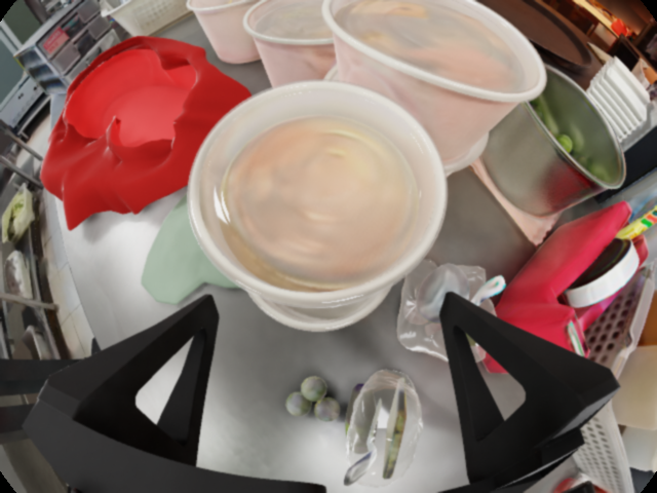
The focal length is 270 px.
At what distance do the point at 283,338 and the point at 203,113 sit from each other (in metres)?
0.214

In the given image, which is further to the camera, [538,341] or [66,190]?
[66,190]

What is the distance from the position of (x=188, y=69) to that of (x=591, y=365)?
1.407ft

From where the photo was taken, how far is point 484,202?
0.833 ft

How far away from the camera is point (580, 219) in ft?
0.673

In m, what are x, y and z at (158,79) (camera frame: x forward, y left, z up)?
(0.300, 0.253, 0.248)

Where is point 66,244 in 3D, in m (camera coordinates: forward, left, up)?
(0.240, 0.340, 0.002)

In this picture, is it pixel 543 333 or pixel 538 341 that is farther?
pixel 543 333

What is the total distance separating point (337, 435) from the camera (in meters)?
0.194

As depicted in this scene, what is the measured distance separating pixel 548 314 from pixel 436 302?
0.087 meters

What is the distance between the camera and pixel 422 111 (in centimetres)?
12.1

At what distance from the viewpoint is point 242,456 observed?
0.186 m

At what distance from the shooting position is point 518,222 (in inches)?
9.68

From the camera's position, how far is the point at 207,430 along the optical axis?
7.54 inches

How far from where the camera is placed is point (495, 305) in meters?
0.224

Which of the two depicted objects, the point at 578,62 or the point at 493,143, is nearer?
the point at 493,143

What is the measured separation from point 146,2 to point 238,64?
0.936ft
